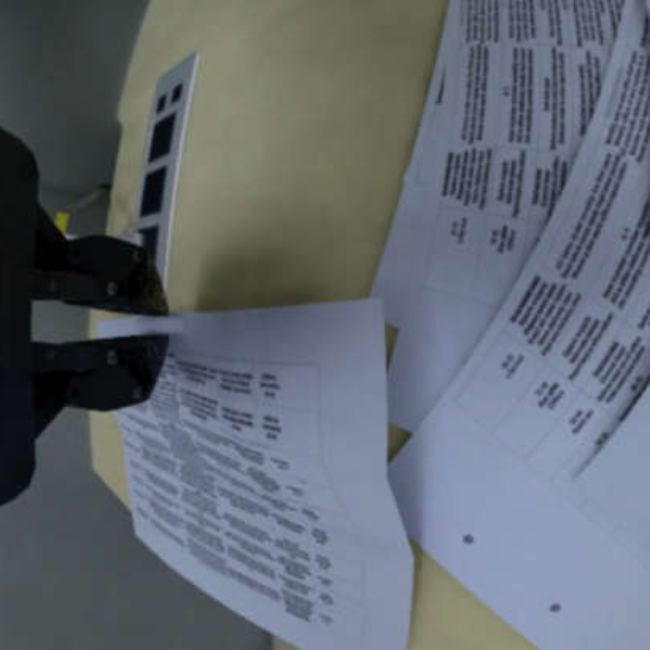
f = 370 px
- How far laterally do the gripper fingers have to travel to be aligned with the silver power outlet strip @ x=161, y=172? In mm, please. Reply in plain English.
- It's 32 millimeters to the left.
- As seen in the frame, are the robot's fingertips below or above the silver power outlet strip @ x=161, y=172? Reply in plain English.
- The robot's fingertips appear below the silver power outlet strip @ x=161, y=172 in the frame.
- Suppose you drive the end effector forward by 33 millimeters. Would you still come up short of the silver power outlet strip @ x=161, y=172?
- yes
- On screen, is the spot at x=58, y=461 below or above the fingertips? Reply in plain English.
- In the photo, the spot at x=58, y=461 is below the fingertips.
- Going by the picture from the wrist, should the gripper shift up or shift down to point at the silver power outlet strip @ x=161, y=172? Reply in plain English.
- Head up to aim at the silver power outlet strip @ x=161, y=172.
